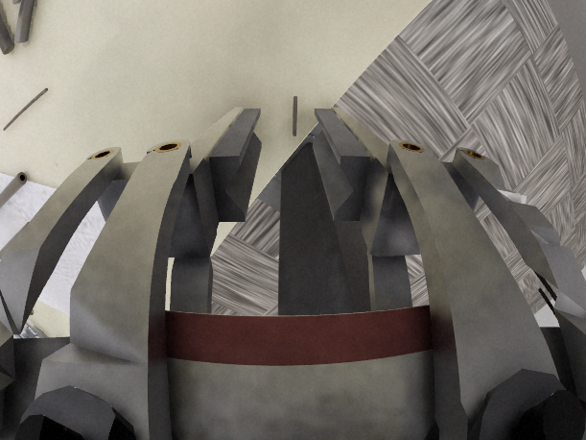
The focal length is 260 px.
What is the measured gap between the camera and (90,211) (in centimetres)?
15.1

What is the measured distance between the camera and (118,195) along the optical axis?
0.163 feet

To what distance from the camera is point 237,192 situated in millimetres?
72

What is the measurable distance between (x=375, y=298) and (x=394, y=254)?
0.049 feet

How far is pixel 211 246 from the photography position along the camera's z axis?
6.3 centimetres

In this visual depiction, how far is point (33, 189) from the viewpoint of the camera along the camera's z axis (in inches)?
5.37

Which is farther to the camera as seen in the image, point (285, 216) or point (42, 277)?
point (285, 216)

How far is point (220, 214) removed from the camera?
2.73 inches

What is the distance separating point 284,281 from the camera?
1.550ft

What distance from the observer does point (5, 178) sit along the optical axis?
0.127m

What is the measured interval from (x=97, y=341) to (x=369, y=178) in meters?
0.062

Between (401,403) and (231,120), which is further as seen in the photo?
(231,120)

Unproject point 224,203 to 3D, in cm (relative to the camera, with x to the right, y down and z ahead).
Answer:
(-1.8, -0.4, 6.7)

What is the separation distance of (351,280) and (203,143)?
334 millimetres

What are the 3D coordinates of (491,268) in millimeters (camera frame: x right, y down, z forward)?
(20, 5, 21)

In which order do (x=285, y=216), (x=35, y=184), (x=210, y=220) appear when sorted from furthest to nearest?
(x=285, y=216) > (x=35, y=184) > (x=210, y=220)

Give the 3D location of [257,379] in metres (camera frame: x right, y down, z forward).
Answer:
(-0.003, 0.013, 0.018)

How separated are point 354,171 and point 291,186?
0.663m

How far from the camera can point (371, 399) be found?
0.016 metres

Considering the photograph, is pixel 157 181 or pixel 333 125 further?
pixel 333 125

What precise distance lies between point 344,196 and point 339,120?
0.038 meters

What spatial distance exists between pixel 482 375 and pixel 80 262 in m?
0.269

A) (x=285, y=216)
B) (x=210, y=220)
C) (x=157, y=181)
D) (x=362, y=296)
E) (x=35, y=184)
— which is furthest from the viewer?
(x=285, y=216)
